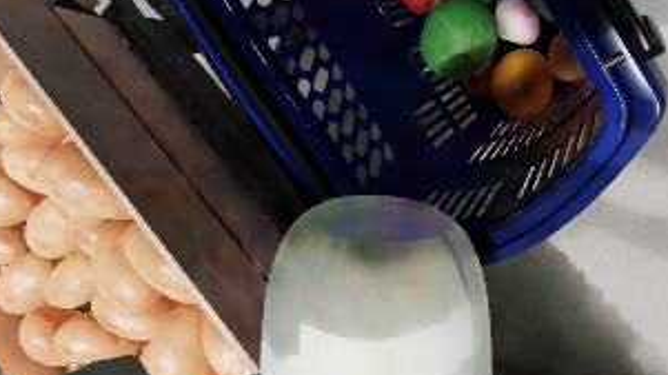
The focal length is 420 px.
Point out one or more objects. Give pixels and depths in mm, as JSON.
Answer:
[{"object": "white green napa cabbage", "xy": [391, 353], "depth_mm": 95}, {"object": "blue basket", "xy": [389, 100], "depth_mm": 504}]

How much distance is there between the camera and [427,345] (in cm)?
9.6

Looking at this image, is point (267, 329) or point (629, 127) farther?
point (629, 127)

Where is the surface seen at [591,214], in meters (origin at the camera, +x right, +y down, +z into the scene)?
(0.400, 0.040, 0.581)

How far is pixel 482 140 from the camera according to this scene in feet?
1.714

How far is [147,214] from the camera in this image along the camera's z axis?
33.5 centimetres

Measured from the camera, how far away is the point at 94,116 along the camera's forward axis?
0.369 metres

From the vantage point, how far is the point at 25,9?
1.323 ft

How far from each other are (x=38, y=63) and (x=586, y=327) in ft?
2.654

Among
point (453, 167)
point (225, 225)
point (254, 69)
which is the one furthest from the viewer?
point (453, 167)

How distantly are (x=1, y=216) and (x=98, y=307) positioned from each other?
0.175 m

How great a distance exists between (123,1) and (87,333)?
0.359 meters

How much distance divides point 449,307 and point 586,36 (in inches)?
7.72

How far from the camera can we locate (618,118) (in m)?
0.215

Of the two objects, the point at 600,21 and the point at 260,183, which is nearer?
the point at 600,21

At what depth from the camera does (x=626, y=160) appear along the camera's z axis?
21.9 centimetres

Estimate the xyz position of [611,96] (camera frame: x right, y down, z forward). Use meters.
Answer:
(0.161, -0.052, 0.213)

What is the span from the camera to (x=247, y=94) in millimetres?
434
